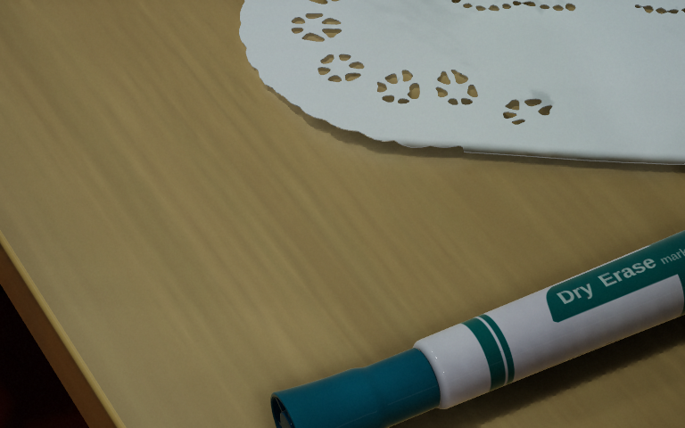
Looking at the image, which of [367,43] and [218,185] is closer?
[218,185]

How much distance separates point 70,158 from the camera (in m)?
0.386

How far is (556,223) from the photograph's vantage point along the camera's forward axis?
37.7cm

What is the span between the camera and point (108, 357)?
1.140ft

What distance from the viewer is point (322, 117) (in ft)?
1.288

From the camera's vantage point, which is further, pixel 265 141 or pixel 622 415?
pixel 265 141

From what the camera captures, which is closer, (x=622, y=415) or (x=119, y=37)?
(x=622, y=415)

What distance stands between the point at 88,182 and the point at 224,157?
1.40 inches

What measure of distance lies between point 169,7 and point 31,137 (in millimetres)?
60

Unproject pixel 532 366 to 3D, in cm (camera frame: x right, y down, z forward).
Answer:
(4.3, 3.4, 33.6)

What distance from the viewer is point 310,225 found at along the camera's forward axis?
0.375 metres

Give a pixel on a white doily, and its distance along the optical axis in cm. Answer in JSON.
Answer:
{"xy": [636, 53], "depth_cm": 41.5}

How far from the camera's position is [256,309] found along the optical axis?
357 millimetres

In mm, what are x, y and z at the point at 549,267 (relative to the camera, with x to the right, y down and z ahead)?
(51, 13, 368)

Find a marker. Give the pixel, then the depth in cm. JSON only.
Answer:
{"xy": [475, 358], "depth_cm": 33.0}

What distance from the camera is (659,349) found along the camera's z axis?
354 millimetres

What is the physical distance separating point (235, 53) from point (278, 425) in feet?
0.402

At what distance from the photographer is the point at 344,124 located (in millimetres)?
391

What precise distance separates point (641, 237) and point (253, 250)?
0.098 m
